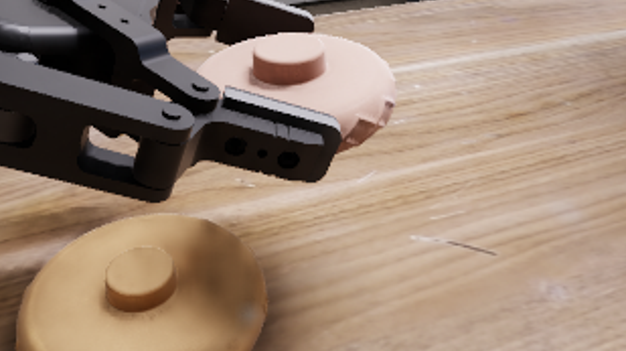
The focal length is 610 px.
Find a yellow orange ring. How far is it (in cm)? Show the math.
Location: (152, 293)
Opposite edges: (18, 316), (265, 316)
Apparent size = 265 - 18 = 247 px
True size ~ 8.9 cm
Distance = focal length * true size / apparent size = 610 * 8.9 / 247 = 22.0 cm
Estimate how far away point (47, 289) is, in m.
0.231
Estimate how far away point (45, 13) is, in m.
0.175
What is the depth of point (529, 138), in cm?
34.7
